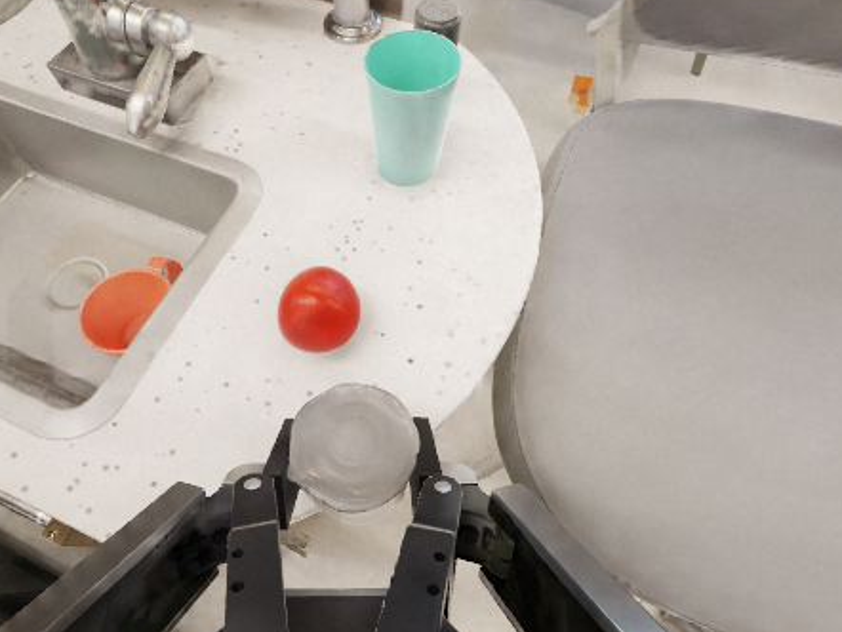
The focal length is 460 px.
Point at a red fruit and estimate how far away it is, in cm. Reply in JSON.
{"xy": [313, 324], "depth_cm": 20.2}
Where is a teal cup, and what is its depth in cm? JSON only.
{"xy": [418, 101], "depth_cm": 21.8}
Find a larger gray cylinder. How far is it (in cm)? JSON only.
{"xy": [376, 434], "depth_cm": 15.1}
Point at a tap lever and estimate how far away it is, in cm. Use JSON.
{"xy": [147, 107], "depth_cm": 26.2}
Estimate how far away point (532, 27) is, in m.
1.238
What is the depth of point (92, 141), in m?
0.306
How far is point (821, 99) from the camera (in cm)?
112.0
